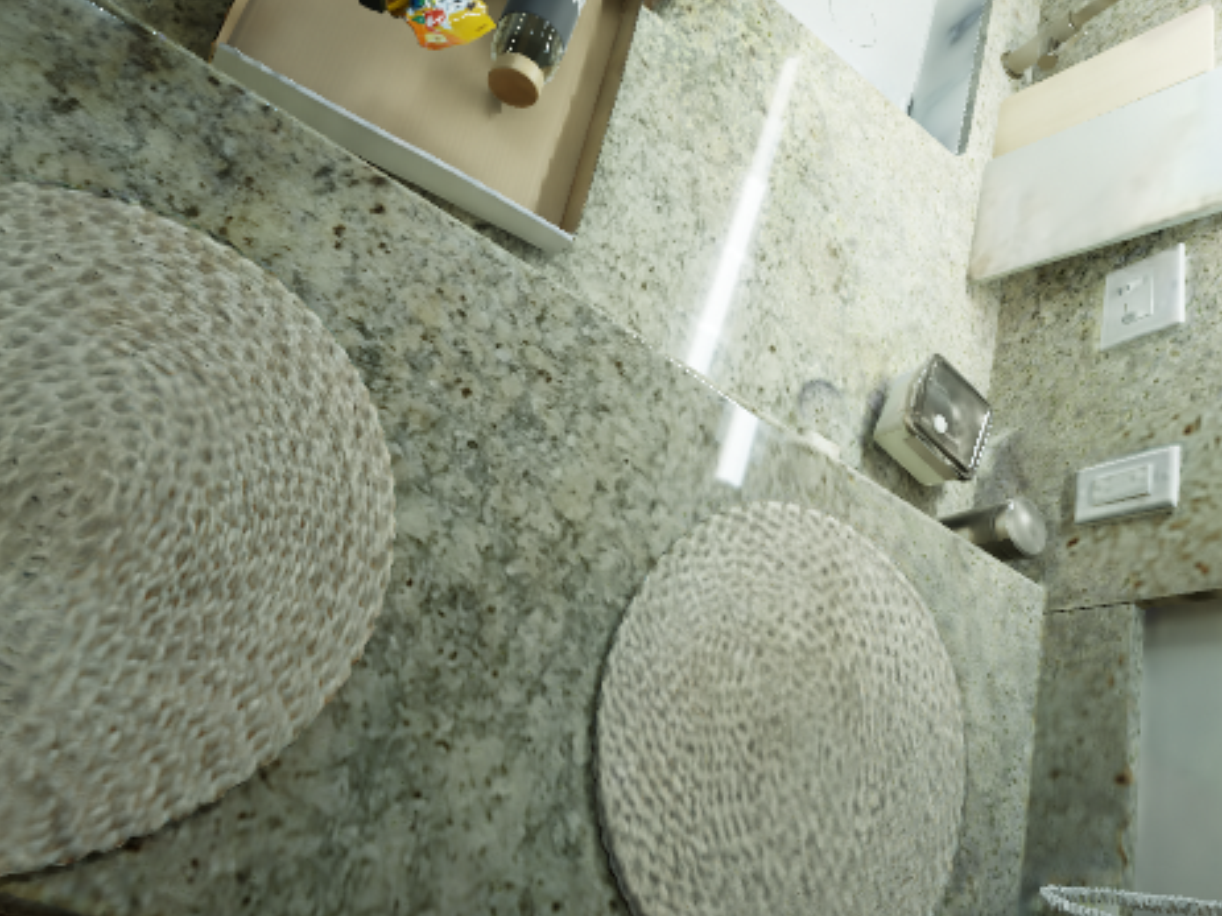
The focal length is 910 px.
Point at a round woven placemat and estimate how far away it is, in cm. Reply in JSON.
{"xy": [779, 637], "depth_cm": 76.2}
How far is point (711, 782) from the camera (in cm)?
68.9
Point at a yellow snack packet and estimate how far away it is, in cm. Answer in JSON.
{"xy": [436, 14], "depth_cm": 73.2}
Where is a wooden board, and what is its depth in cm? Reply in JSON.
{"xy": [1123, 64], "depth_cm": 127.5}
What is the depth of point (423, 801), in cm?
57.6
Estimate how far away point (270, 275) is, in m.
0.61
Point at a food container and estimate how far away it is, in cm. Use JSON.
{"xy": [959, 418], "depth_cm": 105.8}
